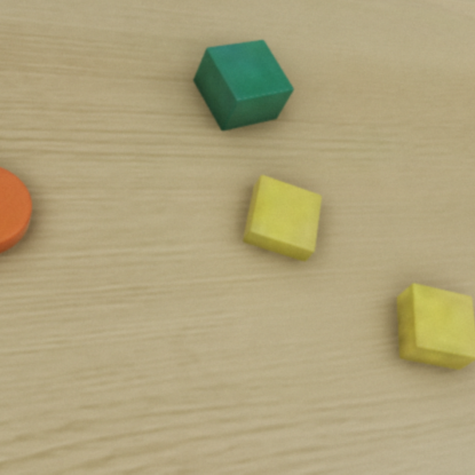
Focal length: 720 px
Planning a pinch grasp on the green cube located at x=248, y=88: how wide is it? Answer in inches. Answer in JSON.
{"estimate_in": 1.6}
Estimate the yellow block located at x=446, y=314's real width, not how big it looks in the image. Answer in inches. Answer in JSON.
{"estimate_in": 1.4}
